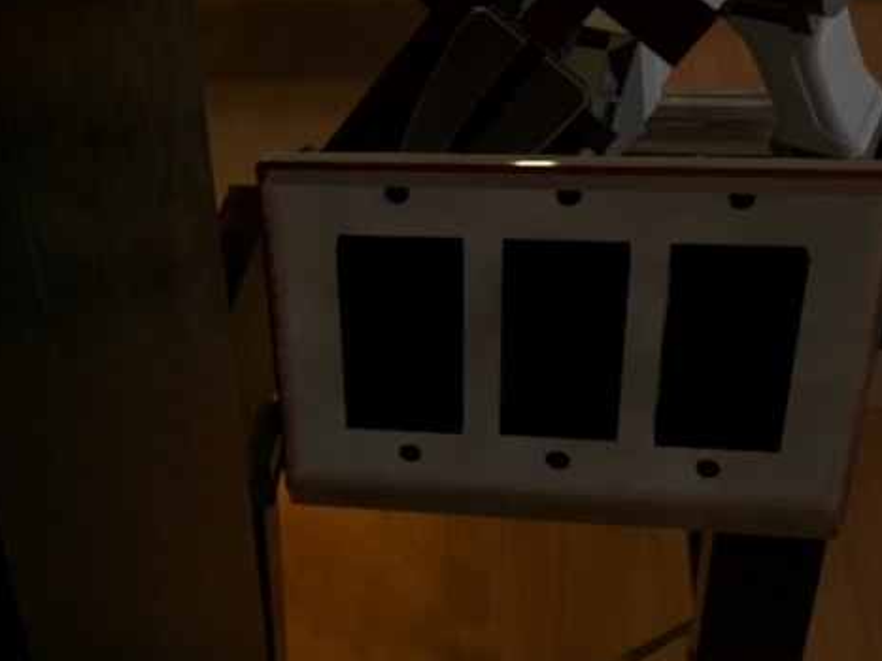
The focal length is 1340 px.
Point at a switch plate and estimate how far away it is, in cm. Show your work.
Position in the image: (508, 393)
Edges: (272, 337), (878, 350)
Span in pixels = √((878 − 272)² + (350 − 337)²) = 606 px
Actual span ≈ 17.4 cm
Distance from the camera = focal length × actual span / span in pixels = 1340 × 17.4 / 606 = 38.5 cm
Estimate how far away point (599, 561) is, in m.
1.88
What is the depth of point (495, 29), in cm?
45.9
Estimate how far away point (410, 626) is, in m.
1.81
